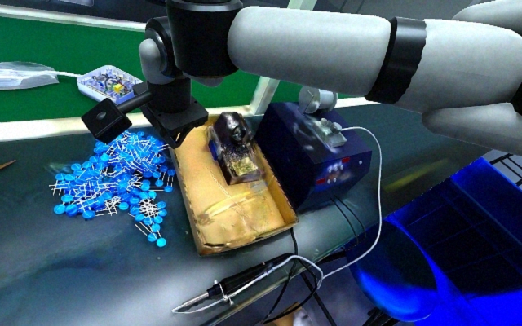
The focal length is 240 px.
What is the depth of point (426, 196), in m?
1.06
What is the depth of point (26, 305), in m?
0.28
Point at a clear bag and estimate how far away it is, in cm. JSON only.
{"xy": [15, 74], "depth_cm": 44.7}
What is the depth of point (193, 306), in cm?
33.0
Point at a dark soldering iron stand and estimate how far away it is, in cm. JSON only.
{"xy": [230, 133], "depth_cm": 49.1}
